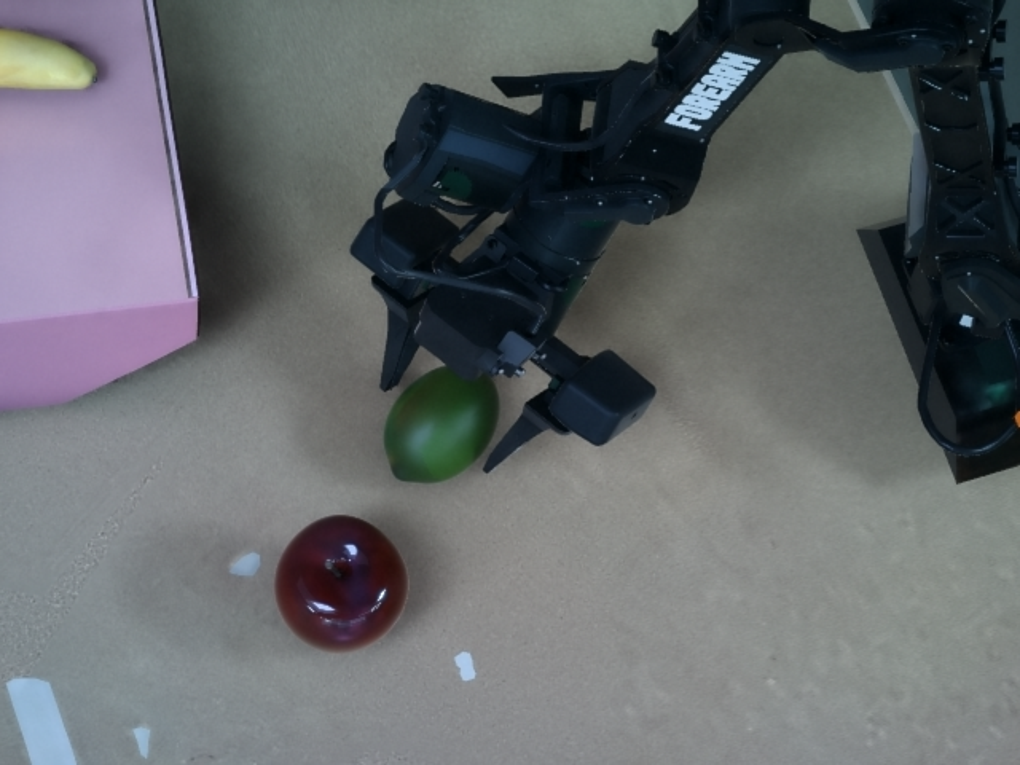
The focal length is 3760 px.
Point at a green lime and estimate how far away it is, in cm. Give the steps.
Location: (442, 440)
Edges: (387, 417), (493, 435)
Span in the image = √((493 − 387)² + (435 − 417)²) = 108 px
True span ≈ 6.2 cm
Depth = focal length × true span ÷ span in the image = 3760 × 6.2 ÷ 108 = 215.9 cm
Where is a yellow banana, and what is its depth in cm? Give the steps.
Location: (29, 56)
Edges: (48, 38), (48, 88)
Span in the image = 88 − 38 = 50 px
True span ≈ 2.8 cm
Depth = focal length × true span ÷ span in the image = 3760 × 2.8 ÷ 50 = 210.6 cm
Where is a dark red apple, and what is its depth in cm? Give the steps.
Location: (329, 577)
Edges: (293, 632), (388, 537)
Span in the image = √((388 − 293)² + (632 − 537)²) = 134 px
True span ≈ 7.5 cm
Depth = focal length × true span ÷ span in the image = 3760 × 7.5 ÷ 134 = 210.4 cm
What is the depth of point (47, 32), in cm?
215.5
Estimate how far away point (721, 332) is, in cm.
224.9
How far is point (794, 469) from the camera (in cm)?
221.9
